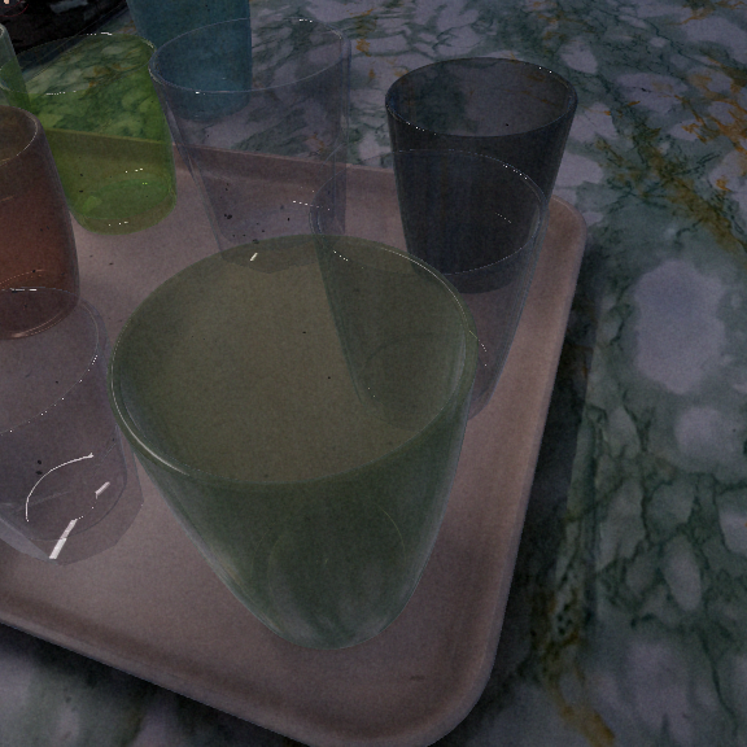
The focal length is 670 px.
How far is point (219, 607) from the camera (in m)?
0.204
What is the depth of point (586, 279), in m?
0.307
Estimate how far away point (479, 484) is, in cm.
22.9
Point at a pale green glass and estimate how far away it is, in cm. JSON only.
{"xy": [298, 459], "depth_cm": 21.6}
